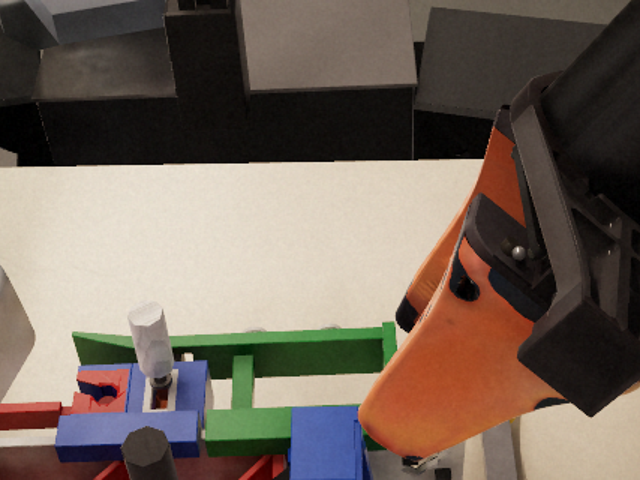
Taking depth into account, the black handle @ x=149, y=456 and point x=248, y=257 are 0.22 meters apart.
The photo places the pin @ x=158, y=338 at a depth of 0.41 meters.
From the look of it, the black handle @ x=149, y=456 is 0.35 meters from the camera.
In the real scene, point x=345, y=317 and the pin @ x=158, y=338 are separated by 0.14 meters, point to point.
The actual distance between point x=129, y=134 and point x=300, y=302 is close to 0.33 meters.
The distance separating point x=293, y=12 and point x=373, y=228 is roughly 0.33 meters.
